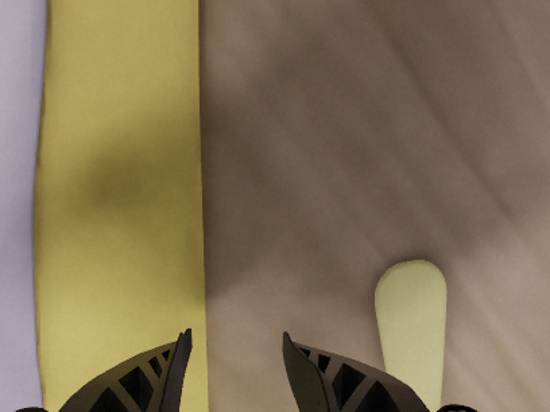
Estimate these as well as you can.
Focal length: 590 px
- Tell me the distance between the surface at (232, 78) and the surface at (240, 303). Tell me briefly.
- Around 2.8 inches.
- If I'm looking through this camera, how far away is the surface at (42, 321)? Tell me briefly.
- Looks like 6.9 inches.
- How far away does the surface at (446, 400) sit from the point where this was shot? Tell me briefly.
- 8.5 inches or so.
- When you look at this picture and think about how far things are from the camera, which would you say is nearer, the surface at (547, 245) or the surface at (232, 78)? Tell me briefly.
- The surface at (232, 78), it seems.
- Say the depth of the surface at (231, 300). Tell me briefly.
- About 7.2 inches.
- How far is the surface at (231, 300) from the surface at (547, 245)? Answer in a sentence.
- My estimate is 3.9 inches.
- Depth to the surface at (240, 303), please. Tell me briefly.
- Somewhere near 7.2 inches.
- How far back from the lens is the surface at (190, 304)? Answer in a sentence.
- The surface at (190, 304) sits about 7.1 inches away.
